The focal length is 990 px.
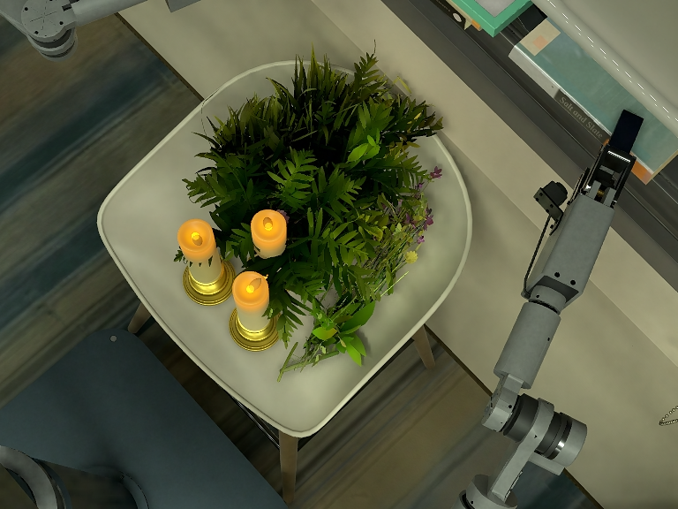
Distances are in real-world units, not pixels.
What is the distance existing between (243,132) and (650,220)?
0.51 m

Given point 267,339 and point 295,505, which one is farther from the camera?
point 295,505

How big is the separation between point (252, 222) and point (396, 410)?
101.6cm

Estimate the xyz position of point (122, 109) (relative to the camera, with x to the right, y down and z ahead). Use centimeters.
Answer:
(-48.2, -32.3, 219.7)

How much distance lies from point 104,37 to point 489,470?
4.185ft

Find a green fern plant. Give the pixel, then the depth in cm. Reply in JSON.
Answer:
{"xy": [310, 220], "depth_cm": 117.4}

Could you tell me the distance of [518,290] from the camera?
1.48 meters

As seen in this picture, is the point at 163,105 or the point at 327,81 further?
the point at 163,105

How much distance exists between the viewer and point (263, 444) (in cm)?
201.8

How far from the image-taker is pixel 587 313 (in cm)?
132.3

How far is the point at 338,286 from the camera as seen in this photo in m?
1.17

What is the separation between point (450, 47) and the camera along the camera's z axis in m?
1.26

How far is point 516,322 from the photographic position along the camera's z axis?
3.211 feet

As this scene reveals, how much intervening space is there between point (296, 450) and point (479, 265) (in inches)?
18.00

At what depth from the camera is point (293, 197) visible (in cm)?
118.8

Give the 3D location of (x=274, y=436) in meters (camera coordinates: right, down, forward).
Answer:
(-0.115, 0.321, 1.746)

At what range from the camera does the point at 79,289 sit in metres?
2.08

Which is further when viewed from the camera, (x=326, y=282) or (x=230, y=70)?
(x=230, y=70)
